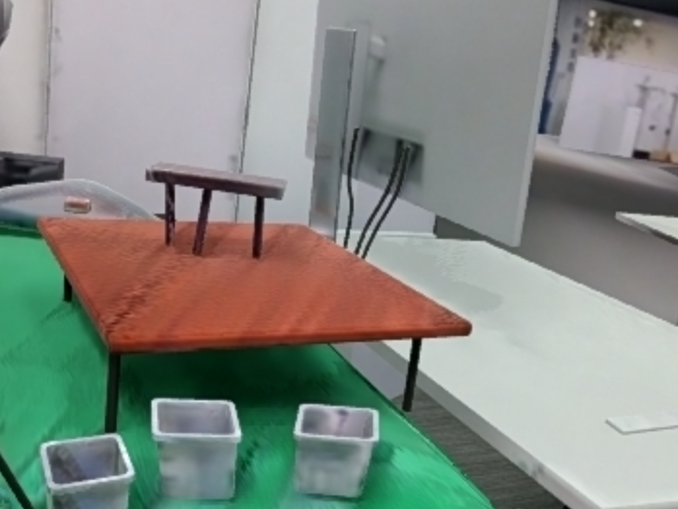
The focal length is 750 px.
The small tub near (337, 447) appears at a camera distance of 48.2 centimetres.
Point (265, 284) appears at a camera distance of 65.0 centimetres.
Measured from the camera, the closer of point (405, 109) and point (72, 459) is point (72, 459).
The depth at point (136, 356) is 68.0 centimetres.
The camera is separated from point (408, 191) by 101.9 centimetres.
In this image, the depth of point (461, 49) is roughly 91.6 centimetres.
Looking through the camera, point (150, 222) is about 80.2 centimetres away.
